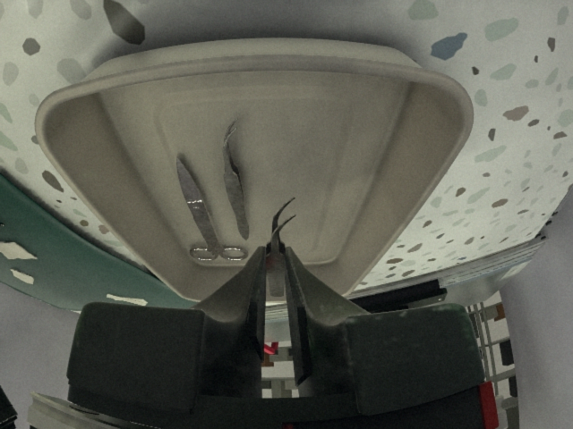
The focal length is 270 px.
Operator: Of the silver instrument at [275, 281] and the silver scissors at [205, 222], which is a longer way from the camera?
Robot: silver scissors
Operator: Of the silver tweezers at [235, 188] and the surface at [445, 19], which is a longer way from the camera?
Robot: silver tweezers at [235, 188]
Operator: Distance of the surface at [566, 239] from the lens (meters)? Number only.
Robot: 0.247
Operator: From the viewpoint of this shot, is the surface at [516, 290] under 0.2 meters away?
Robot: no
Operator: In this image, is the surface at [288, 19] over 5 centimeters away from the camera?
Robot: yes
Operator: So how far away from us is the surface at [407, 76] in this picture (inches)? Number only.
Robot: 2.5
